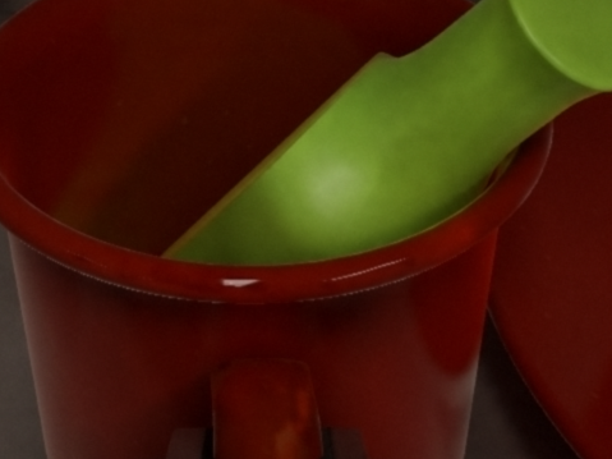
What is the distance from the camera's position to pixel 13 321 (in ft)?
0.902

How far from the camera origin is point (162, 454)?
0.586 ft

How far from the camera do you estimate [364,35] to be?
21.4cm

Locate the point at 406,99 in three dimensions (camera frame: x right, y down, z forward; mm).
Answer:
(14, -18, 160)

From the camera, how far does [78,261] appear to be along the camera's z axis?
0.490 ft

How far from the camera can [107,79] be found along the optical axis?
0.699ft

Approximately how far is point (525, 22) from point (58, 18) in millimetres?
90

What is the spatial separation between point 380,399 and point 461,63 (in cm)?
5.3

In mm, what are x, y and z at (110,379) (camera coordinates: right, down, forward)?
(-29, 22, 172)

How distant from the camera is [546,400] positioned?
22.0 centimetres

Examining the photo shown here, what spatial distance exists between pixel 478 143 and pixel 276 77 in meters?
0.076

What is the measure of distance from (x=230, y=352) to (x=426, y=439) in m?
0.045

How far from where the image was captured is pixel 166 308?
0.158m

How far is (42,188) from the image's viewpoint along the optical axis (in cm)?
20.7

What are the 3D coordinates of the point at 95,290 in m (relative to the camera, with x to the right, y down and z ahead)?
(-0.029, 0.008, 0.161)

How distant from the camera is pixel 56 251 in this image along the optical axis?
151mm
